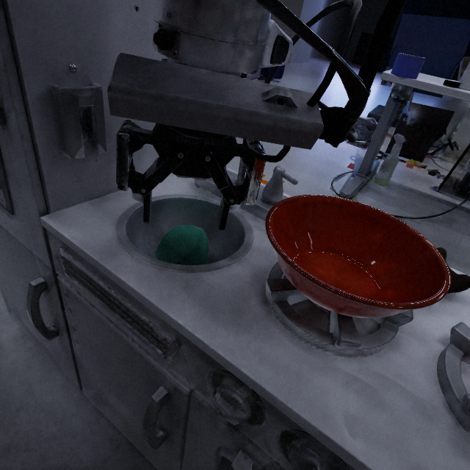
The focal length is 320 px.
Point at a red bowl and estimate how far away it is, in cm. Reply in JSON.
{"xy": [321, 261], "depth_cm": 33.1}
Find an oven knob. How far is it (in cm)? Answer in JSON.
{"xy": [233, 414], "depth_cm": 26.5}
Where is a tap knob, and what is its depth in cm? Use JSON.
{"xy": [273, 195], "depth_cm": 42.7}
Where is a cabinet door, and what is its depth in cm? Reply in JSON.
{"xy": [134, 383], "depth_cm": 40.5}
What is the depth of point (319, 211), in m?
0.345
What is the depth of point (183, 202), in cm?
45.0
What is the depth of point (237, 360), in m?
0.252
